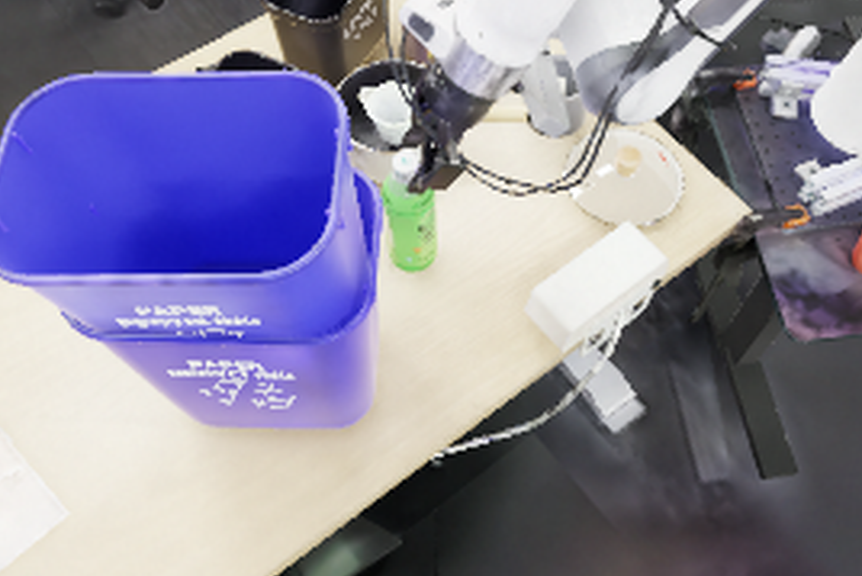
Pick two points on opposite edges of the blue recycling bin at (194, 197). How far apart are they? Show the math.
Real size: about 22.2 cm
Opposite edges: (172, 74), (172, 333)
Apparent size = 333 - 74 = 259 px
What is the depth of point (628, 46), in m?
0.73
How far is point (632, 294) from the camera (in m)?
1.10
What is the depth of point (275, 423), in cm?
99.6
